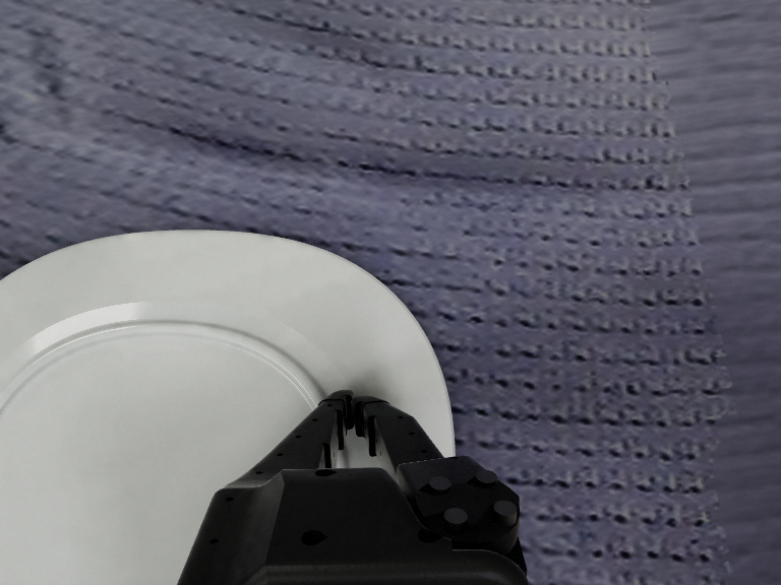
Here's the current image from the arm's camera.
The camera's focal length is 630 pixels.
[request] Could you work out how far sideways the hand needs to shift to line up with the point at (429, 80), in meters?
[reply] 0.014 m to the right.
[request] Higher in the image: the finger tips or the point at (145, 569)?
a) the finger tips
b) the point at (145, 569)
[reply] a) the finger tips
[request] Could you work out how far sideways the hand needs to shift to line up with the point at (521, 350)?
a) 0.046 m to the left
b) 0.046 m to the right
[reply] b) 0.046 m to the right
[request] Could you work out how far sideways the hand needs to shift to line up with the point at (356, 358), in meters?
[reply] 0.013 m to the left.
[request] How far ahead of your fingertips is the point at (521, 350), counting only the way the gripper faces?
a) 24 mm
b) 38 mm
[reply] a) 24 mm
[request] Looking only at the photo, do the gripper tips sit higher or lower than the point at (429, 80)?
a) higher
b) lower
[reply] b) lower
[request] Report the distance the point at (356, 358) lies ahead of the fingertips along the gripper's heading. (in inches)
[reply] 0.4 in.
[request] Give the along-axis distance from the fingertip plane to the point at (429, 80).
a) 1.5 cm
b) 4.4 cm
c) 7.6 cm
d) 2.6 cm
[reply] c) 7.6 cm
